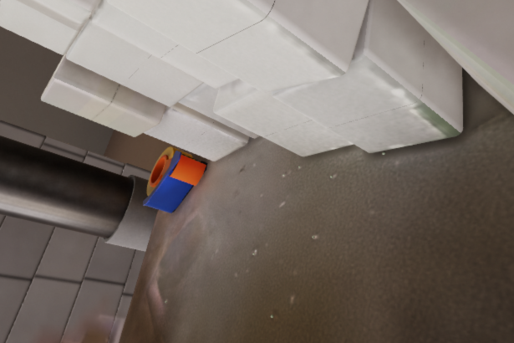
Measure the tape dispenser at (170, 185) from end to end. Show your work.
True size ≈ 13.1 cm
Endpoints: (159, 209), (187, 153)
Size in pixels = √((187 − 159)² + (209 − 153)²) = 63 px
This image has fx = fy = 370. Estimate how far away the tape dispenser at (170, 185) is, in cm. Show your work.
Depth = focal length × true size / size in pixels = 370 × 13.1 / 63 = 76.9 cm
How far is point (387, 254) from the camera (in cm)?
36.3
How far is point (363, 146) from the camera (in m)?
0.417
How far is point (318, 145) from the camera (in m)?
0.480
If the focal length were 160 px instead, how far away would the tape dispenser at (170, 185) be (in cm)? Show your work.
Depth = focal length × true size / size in pixels = 160 × 13.1 / 63 = 33.3 cm
